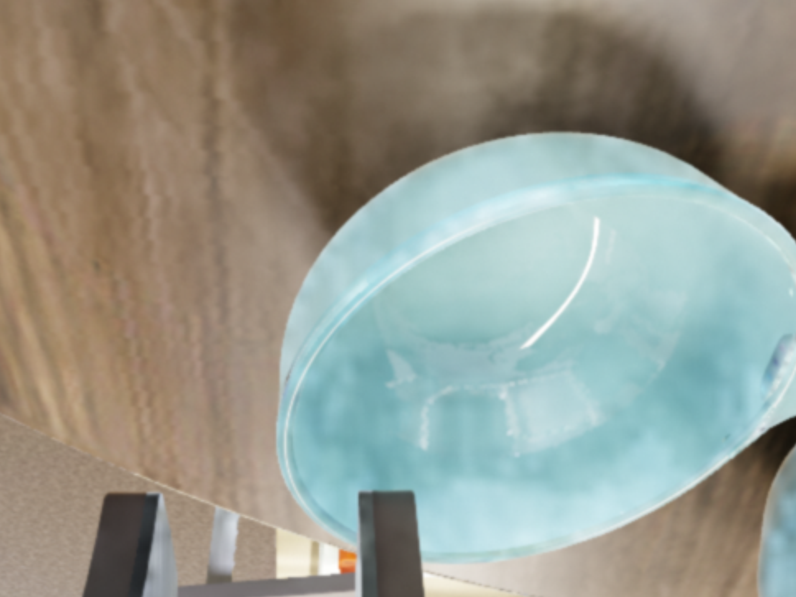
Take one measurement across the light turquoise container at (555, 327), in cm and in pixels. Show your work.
Real size ≈ 7.7 cm
Opposite edges: (284, 481), (762, 211)
Apparent size = √((762 - 284)² + (481 - 211)²) = 549 px
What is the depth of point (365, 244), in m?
0.12
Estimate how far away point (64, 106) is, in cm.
15.2
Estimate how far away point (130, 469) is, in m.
0.21
